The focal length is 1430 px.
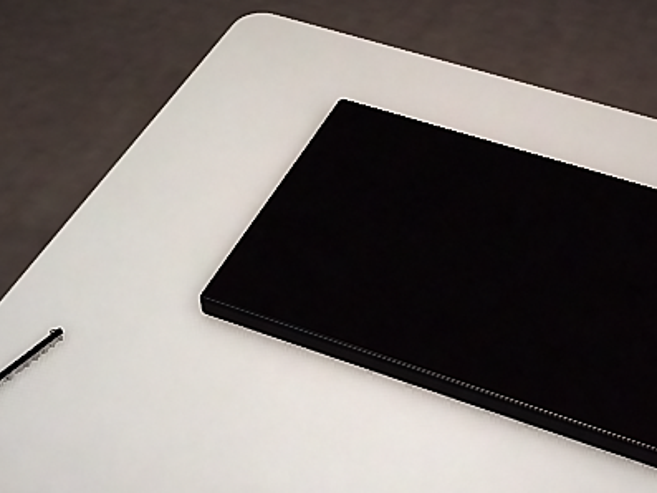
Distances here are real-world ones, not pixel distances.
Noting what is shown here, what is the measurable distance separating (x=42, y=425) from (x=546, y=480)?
0.368m

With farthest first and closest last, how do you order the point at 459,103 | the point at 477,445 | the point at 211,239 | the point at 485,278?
the point at 459,103, the point at 211,239, the point at 485,278, the point at 477,445

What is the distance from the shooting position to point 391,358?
1057 millimetres

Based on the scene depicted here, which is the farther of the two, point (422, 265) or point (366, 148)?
point (366, 148)

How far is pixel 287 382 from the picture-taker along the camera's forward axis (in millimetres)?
1073

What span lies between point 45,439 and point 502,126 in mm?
487

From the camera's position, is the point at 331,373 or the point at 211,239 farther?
the point at 211,239

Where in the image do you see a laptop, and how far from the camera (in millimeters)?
(447,232), 1145 millimeters

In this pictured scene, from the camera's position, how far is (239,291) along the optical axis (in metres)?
1.108

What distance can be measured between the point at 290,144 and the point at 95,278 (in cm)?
21.7

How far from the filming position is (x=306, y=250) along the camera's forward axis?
3.726 feet

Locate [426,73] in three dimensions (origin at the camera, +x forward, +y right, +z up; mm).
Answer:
(1319, 90, 160)

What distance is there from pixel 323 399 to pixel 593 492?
209mm

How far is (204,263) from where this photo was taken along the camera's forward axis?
3.808 ft

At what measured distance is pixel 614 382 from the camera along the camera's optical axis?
40.66 inches

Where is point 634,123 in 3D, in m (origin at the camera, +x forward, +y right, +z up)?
(1.263, 0.273, 0.110)

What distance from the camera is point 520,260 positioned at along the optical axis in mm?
1121

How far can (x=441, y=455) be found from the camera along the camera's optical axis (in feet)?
3.351
